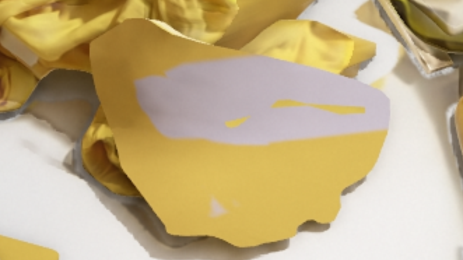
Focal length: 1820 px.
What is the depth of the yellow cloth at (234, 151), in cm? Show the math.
Actual size ~ 14.0 cm
Edges: (234, 245), (236, 50)
Apparent size = sqrt((236 - 234)**2 + (245 - 50)**2) = 195 px
Distance = focal length * actual size / apparent size = 1820 * 14.0 / 195 = 130.7 cm
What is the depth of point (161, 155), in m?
1.30
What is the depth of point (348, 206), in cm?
136.0
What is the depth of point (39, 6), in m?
1.31
